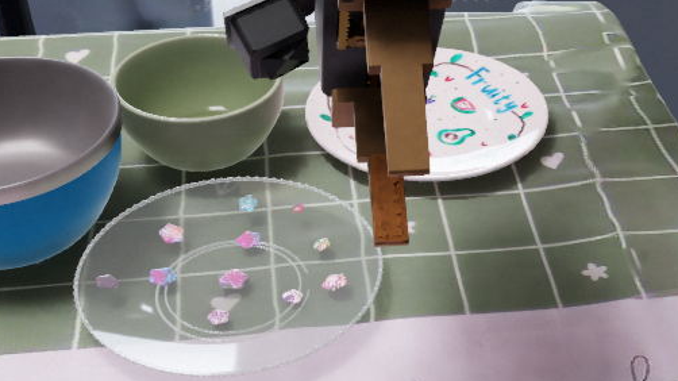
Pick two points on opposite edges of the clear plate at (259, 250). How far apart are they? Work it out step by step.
Real size ≈ 14.5 cm
Opposite edges: (75, 302), (382, 251)
Size in pixels = √((382 − 75)² + (302 − 251)²) = 311 px
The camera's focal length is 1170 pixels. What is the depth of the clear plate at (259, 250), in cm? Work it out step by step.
Depth = focal length × real size ÷ size in pixels = 1170 × 14.5 ÷ 311 = 54.5 cm
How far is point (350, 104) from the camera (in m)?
0.466
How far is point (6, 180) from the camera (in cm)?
61.1
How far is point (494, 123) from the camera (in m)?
0.692
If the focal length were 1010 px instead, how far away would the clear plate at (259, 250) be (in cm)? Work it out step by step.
Depth = focal length × real size ÷ size in pixels = 1010 × 14.5 ÷ 311 = 47.1 cm
